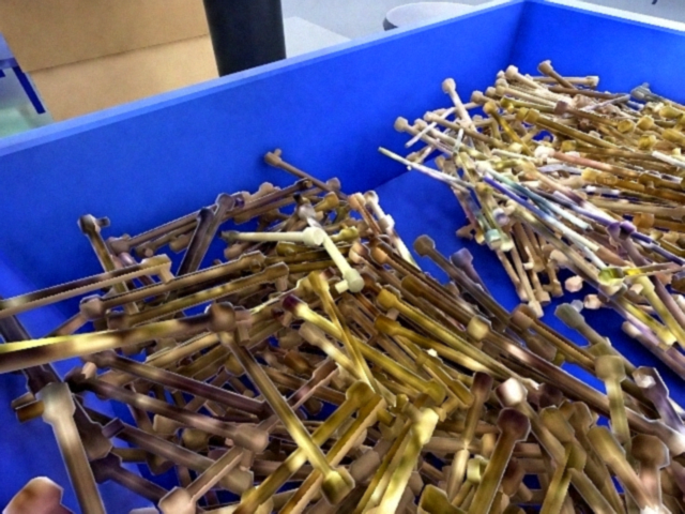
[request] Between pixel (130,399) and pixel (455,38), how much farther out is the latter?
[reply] about 8.5 in
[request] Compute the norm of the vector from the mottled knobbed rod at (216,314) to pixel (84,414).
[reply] about 2.4 in
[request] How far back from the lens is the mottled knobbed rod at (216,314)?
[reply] about 5.3 in
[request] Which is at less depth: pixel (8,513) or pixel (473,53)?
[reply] pixel (8,513)
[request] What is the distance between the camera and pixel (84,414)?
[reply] about 5.5 in
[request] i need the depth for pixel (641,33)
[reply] about 13.7 in
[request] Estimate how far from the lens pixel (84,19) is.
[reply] about 39.8 in
